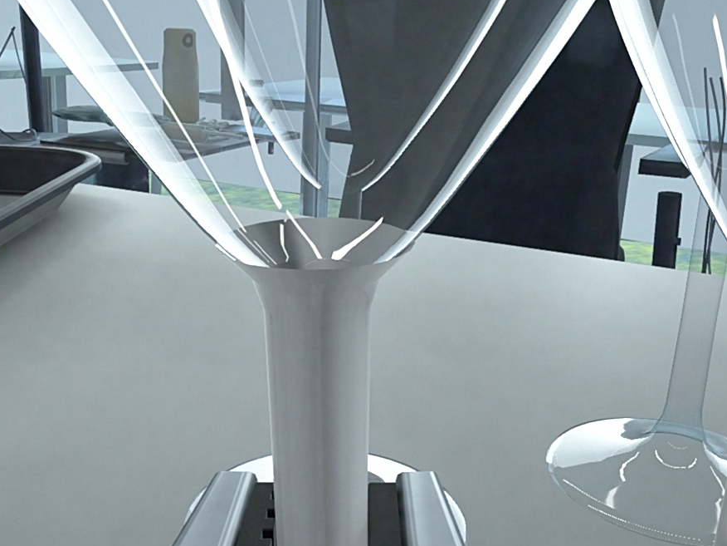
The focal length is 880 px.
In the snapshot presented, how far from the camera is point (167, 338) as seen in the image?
0.319m

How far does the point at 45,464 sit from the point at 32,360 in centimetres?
7.4

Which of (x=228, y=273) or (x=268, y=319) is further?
(x=228, y=273)

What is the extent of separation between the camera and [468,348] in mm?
324

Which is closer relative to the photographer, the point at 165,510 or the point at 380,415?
the point at 165,510

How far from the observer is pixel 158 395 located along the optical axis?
273 millimetres

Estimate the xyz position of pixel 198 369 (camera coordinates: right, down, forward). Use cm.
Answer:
(-5.5, 3.2, 29.4)

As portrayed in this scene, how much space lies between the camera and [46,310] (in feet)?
1.121

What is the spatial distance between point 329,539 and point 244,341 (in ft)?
0.798

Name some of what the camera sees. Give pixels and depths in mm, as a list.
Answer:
- clear wine glass (664, 491): 219 mm

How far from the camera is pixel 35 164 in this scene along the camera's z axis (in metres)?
0.528

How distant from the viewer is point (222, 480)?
90mm

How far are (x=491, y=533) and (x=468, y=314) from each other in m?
0.160

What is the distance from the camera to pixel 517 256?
45.4 cm

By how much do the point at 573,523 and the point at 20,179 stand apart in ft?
1.375

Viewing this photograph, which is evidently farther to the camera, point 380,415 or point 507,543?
point 380,415

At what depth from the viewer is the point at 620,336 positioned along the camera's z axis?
0.345 m

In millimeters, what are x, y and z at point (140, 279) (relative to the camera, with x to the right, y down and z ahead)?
(-98, 3, 385)
